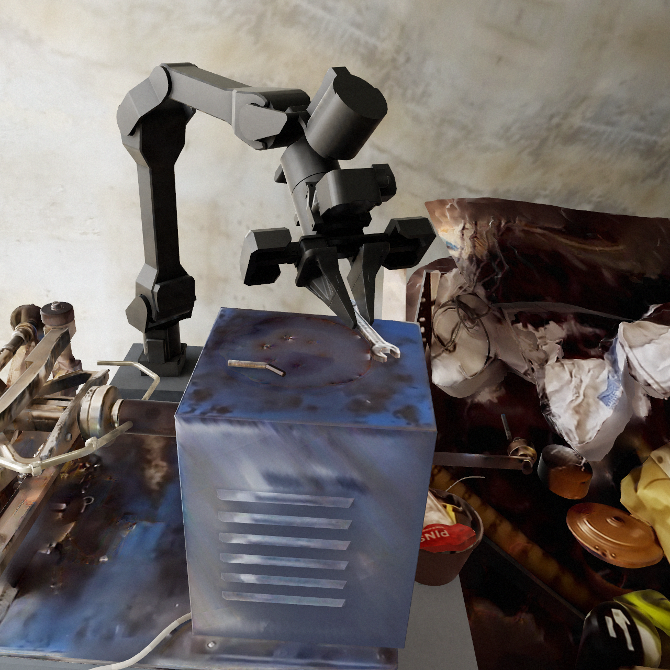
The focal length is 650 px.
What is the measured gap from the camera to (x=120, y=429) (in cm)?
60.5

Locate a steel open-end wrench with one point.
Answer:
(364, 327)

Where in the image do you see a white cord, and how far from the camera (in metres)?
[143, 652], 0.585 metres

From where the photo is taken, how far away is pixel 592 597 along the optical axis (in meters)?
1.303

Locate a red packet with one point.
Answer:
(439, 538)

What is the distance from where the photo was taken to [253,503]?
0.535 m

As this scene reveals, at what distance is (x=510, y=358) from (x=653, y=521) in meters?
0.446

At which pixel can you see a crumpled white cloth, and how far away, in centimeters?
(570,405), 131.2 centimeters

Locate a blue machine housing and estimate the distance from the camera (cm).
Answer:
[264,524], 54.5 cm

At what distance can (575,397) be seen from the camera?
51.87 inches

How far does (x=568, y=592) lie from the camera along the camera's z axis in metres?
1.306

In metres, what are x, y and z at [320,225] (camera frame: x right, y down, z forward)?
(-0.014, -0.102, 0.598)

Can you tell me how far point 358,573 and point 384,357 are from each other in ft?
0.639

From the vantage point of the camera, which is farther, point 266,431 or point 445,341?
point 445,341

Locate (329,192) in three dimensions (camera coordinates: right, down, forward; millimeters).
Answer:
(-5, -124, 562)

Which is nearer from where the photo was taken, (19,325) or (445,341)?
(19,325)

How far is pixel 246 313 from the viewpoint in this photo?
0.652m

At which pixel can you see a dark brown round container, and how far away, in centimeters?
(436, 569), 97.4 centimeters

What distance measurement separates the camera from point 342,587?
0.575 m

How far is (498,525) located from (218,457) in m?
0.982

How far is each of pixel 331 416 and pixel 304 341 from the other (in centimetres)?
12.1

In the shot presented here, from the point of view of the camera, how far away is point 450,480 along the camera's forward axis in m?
1.385

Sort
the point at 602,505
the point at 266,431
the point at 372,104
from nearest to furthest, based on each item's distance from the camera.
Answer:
1. the point at 266,431
2. the point at 372,104
3. the point at 602,505
